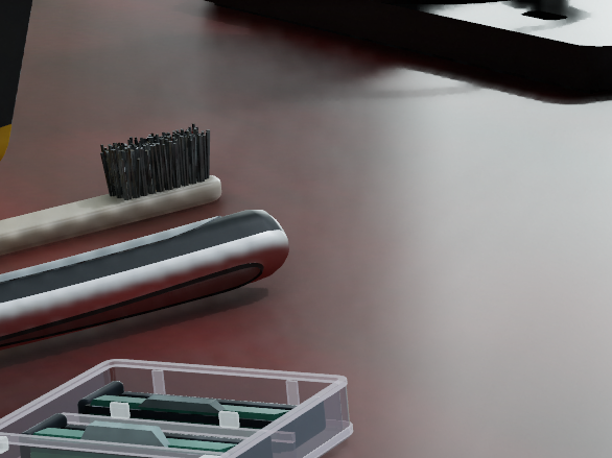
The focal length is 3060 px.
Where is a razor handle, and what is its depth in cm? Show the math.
Location: (240, 251)
Edges: (7, 272), (25, 344)
Span in the image = √((25 - 7)² + (344 - 272)²) = 74 px
Real span ≈ 1.3 cm
Distance = focal length · real span / span in the image = 3060 · 1.3 / 74 = 53.8 cm
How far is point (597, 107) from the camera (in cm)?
67.0
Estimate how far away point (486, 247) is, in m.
0.565
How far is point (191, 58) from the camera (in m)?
0.767
